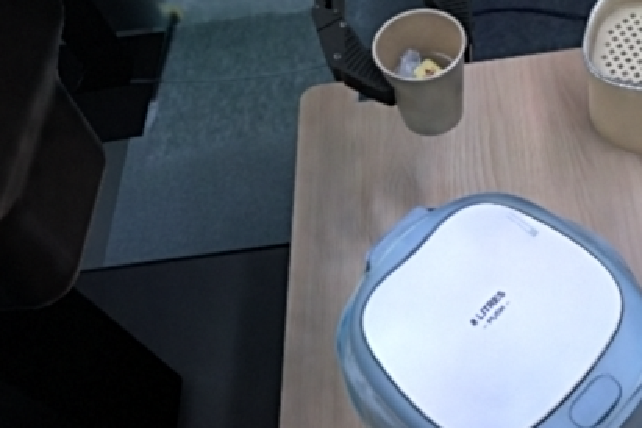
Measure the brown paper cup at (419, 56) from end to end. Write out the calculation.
True span ≈ 9.8 cm
Opposite edges: (419, 9), (419, 134)
Span in pixels = 134 - 9 = 125 px
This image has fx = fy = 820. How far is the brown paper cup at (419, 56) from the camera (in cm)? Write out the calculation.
Depth = focal length · true span / span in pixels = 820 · 9.8 / 125 = 64.3 cm
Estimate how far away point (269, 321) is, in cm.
129.2
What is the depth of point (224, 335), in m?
1.293
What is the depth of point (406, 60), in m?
0.640
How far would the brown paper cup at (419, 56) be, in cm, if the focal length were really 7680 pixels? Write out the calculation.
Depth = focal length · true span / span in pixels = 7680 · 9.8 / 125 = 602.1 cm
